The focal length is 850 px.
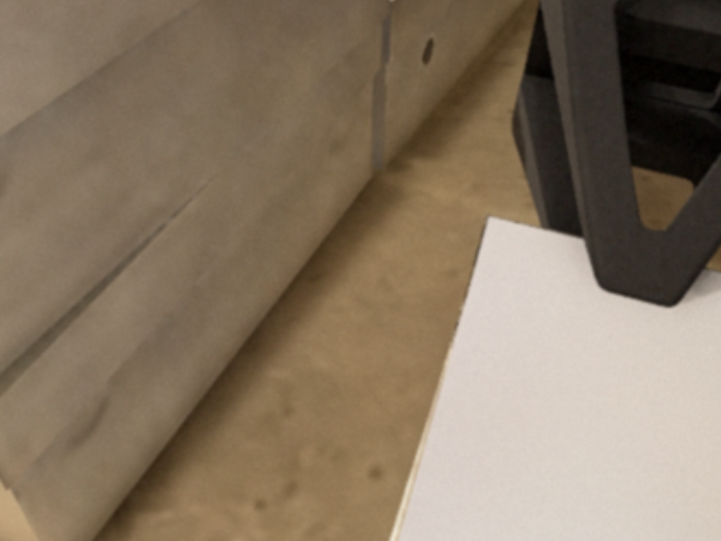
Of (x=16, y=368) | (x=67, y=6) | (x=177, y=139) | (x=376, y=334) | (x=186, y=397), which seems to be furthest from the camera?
(x=376, y=334)

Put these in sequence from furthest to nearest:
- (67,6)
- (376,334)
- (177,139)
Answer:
(376,334), (177,139), (67,6)

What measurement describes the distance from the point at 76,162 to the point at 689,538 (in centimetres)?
13.6

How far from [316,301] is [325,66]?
0.272ft

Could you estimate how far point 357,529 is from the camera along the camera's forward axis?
0.236 meters

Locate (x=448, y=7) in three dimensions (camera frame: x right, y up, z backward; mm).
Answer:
(37, 110, -358)

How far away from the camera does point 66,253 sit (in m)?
0.184

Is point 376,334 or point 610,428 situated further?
point 376,334

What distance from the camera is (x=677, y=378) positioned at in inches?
5.87

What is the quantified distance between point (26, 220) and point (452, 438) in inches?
3.77

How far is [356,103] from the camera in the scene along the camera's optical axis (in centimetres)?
30.8

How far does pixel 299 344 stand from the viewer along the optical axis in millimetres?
285

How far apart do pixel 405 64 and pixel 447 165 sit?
46mm

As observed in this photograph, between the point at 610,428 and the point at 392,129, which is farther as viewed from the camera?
the point at 392,129

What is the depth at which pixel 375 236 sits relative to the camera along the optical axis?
1.062 ft

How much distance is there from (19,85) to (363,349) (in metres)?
0.157

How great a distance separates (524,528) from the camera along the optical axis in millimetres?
130

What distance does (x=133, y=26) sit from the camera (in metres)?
0.173

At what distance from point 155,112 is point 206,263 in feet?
0.175

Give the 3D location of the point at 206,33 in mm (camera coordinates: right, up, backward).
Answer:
(-37, 56, -202)

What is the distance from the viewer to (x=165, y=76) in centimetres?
19.4

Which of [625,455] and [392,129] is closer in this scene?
[625,455]

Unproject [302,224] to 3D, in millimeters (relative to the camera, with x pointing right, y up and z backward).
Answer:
(-20, 16, -298)
